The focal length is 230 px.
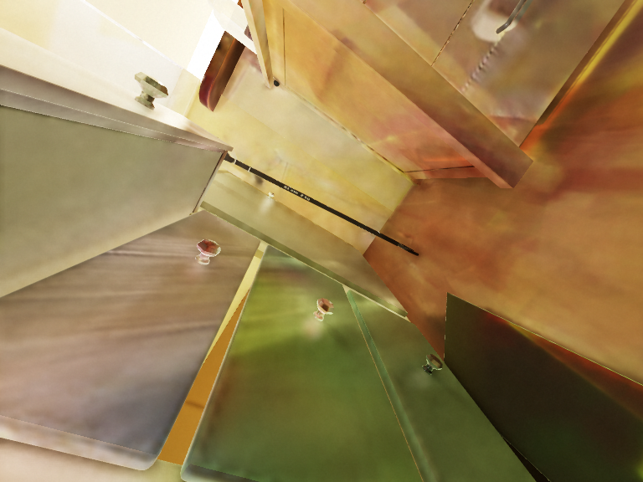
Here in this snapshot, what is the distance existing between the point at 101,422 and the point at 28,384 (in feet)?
0.14

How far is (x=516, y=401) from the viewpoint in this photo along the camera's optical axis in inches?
14.81

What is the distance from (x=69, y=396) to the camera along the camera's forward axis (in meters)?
0.13

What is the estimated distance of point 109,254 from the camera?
8.97 inches

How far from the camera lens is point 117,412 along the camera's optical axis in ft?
0.43

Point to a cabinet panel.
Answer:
(239, 208)

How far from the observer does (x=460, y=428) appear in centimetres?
31.6

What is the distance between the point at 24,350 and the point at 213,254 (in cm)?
17.6

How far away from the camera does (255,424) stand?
16.7cm

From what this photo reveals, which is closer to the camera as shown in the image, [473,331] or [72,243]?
[72,243]

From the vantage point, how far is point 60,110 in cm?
13.4

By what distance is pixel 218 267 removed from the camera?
319 mm

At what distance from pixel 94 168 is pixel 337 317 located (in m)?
0.35

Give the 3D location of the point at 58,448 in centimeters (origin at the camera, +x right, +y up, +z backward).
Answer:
(-13.3, -10.5, -11.6)

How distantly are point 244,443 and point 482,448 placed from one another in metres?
0.33

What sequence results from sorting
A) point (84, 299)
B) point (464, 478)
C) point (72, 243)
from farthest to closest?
point (464, 478) > point (72, 243) > point (84, 299)

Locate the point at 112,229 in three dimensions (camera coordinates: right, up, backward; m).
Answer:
(-0.224, 0.012, -0.247)

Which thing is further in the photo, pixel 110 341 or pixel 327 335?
pixel 327 335
